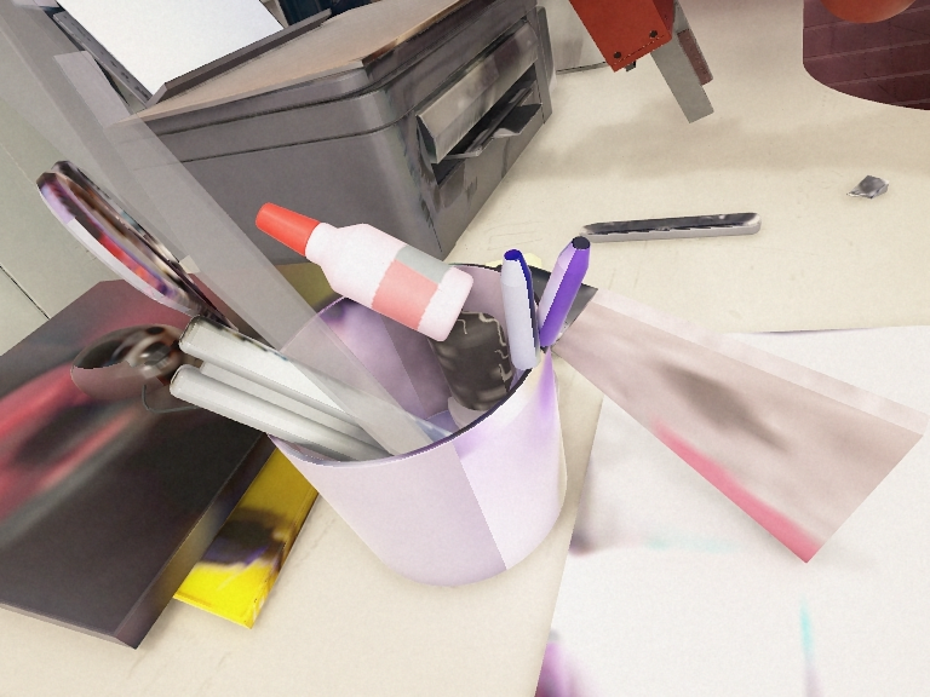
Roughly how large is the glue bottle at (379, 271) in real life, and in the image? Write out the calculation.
True size ~ 7.1 cm
Endpoints: (310, 237), (459, 311)
Size in the image = sqrt((459 - 310)**2 + (311 - 237)**2) = 166 px
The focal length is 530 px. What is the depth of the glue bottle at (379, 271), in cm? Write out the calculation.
Depth = focal length * true size / size in the image = 530 * 7.1 / 166 = 22.7 cm
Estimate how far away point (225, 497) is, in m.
0.279
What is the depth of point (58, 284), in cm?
125.9
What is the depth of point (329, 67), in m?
0.360
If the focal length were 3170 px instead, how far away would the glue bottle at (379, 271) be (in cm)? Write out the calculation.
Depth = focal length * true size / size in the image = 3170 * 7.1 / 166 = 135.6 cm
